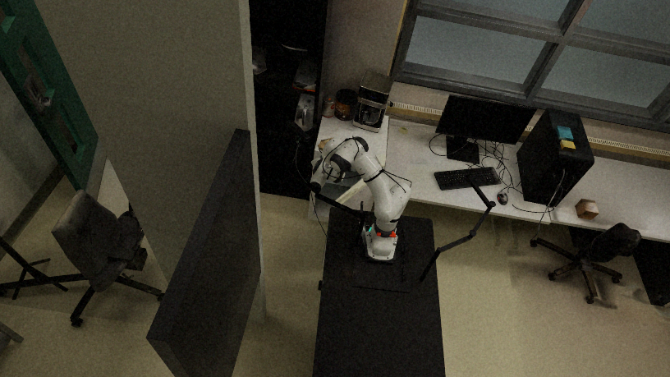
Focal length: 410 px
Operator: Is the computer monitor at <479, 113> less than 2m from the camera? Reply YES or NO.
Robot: NO
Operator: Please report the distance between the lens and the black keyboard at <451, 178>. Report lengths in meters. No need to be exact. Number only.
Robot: 2.9
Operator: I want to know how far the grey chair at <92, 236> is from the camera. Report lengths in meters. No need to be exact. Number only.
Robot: 2.3
